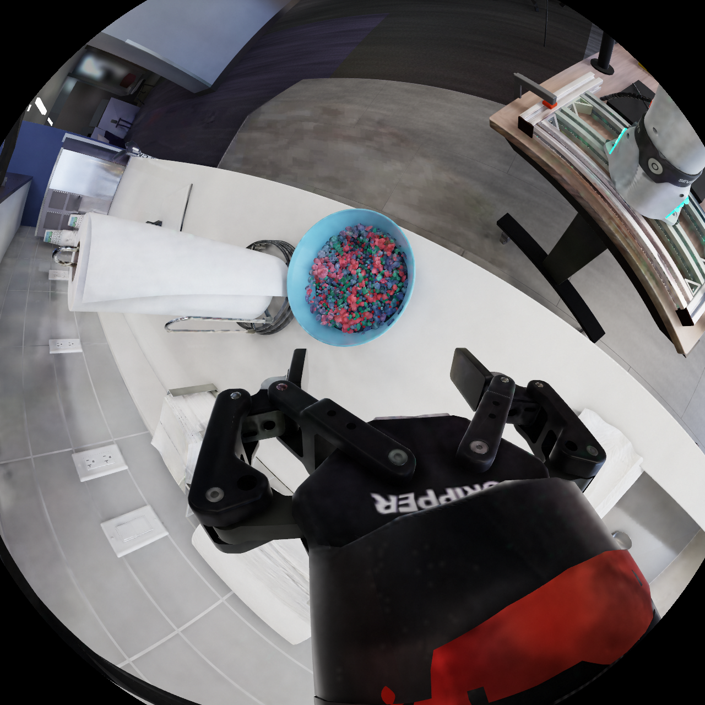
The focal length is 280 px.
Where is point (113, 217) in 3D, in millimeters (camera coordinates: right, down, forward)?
(-242, -137, 188)

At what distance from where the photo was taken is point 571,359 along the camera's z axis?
27.5cm

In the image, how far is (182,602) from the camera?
0.835 feet

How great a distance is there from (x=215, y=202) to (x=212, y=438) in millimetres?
658

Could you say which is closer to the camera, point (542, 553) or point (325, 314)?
point (542, 553)

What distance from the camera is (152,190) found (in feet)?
2.39

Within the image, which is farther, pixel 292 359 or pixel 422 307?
pixel 422 307

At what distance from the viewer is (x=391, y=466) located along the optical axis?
0.07 m

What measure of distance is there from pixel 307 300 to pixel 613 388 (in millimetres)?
437

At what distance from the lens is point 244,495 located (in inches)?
2.45

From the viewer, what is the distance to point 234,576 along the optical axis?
293 millimetres

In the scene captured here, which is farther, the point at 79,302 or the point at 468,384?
the point at 79,302

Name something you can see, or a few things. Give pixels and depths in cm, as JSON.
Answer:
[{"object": "dark wire holder", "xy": [269, 322], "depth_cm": 41.4}, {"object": "colored pebbles", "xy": [371, 267], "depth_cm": 35.3}, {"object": "paper towel roll", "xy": [232, 287], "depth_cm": 30.4}, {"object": "blue bowl", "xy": [327, 337], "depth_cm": 35.9}]

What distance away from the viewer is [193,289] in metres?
0.26

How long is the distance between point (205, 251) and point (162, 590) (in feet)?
1.65

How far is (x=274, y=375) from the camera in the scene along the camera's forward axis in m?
0.47

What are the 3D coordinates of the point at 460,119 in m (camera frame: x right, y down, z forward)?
(0.566, -1.217, 1.038)

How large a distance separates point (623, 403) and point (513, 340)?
187 millimetres
